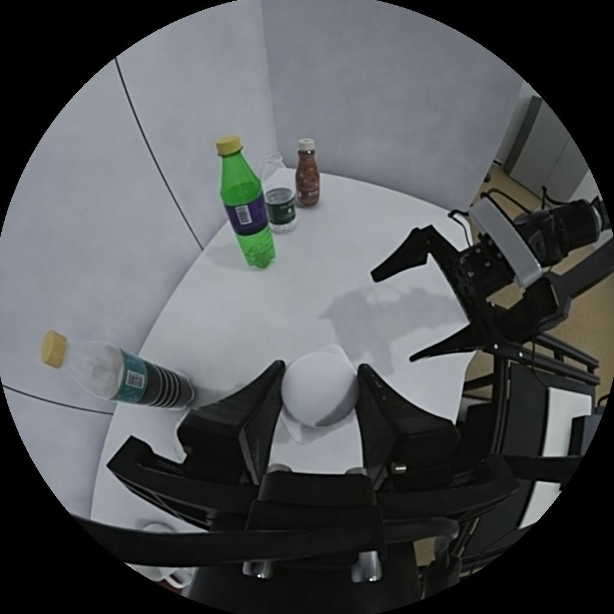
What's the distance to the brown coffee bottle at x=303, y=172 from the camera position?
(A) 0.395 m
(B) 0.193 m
(A) 0.395 m
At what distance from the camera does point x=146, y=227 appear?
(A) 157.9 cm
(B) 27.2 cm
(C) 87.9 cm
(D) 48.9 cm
(B) 27.2 cm
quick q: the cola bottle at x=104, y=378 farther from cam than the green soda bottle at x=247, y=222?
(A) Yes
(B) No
(B) No
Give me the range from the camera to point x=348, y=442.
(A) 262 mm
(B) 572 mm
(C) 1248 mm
(A) 262 mm
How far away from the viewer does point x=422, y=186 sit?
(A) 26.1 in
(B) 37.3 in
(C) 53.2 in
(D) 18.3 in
(D) 18.3 in
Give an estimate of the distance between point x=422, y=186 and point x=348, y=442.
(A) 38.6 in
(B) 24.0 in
(B) 24.0 in
